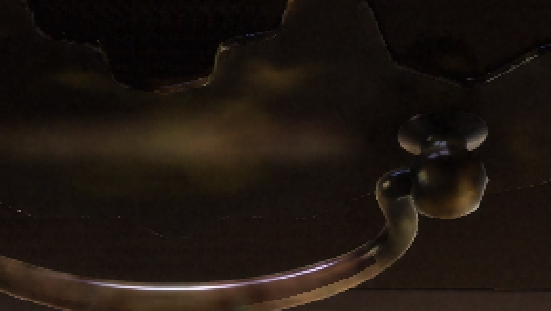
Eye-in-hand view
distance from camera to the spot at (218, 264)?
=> 19.4 cm.
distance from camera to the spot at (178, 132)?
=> 16.0 cm.
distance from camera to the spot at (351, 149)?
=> 16.4 cm.
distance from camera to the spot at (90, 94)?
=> 15.3 cm.
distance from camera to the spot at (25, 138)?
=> 16.1 cm.
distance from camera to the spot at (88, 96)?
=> 15.3 cm.
